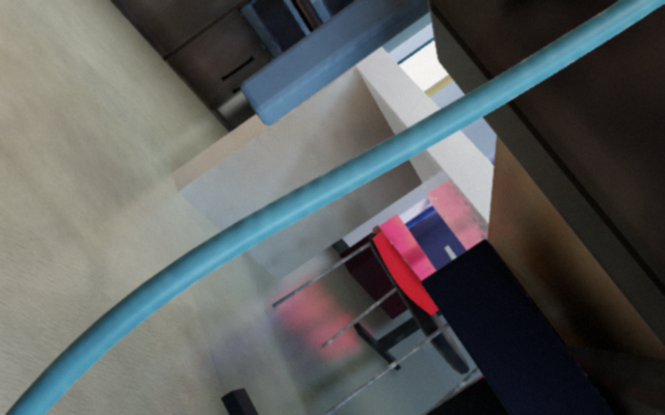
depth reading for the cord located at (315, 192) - 16 centimetres.
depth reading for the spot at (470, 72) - 25 centimetres.
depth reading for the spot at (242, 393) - 129 centimetres.
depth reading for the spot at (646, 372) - 57 centimetres.
